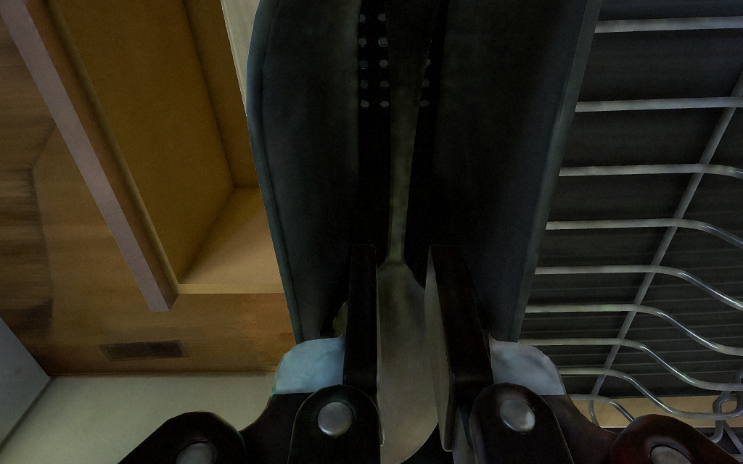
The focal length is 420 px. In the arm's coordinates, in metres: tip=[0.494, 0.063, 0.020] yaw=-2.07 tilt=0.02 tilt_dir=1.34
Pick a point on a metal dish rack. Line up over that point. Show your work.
Metal dish rack: at (732, 444)
Where the gripper would land: (399, 222)
Gap right in the picture ≈ 0.243 m
Gap up in the picture ≈ -0.224 m
Picture right, in the arm's axes = (cos(yaw), sin(yaw)) = (cos(-2.07), sin(-2.07)) = (-0.479, -0.878)
Picture up, in the arm's axes = (-sin(yaw), cos(yaw)) = (0.878, -0.479)
Move = gap right * picture right + gap up * picture up = 0.243 * (-0.479, -0.878) + (-0.224) * (0.878, -0.479) = (-0.313, -0.106) m
New position = tip + move = (0.494, 0.063) + (-0.313, -0.106) = (0.181, -0.043) m
Length of the move = sqrt((-0.313)^2 + (-0.106)^2) = 0.330 m
Lined up before the move (within 0.02 m)? 0.330 >= 0.02, so no
